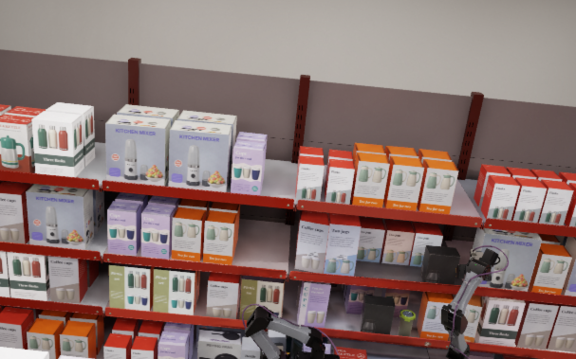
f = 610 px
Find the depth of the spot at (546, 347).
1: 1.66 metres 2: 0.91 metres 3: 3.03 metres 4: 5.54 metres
3
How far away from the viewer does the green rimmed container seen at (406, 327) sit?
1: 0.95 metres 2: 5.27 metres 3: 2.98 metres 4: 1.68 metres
3
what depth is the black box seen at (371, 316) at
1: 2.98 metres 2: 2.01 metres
1
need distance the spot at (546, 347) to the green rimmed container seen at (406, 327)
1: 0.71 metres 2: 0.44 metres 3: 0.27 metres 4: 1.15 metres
1
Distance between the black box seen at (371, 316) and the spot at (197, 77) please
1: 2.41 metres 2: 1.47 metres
2
